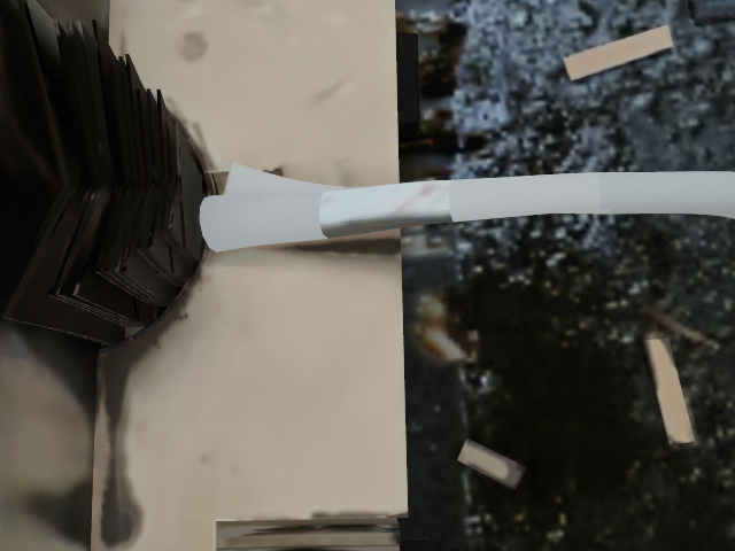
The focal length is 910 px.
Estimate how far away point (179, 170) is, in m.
0.250
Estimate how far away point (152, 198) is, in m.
0.252
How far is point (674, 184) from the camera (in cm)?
23.4
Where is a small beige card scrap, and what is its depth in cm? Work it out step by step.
Pixel: (614, 56)
Endpoints: (566, 69), (670, 36)
Span in pixels = √((670 - 566)² + (69 - 36)²) = 109 px
True span ≈ 8.4 cm
Depth = focal length · true span / span in pixels = 910 · 8.4 / 109 = 70.1 cm
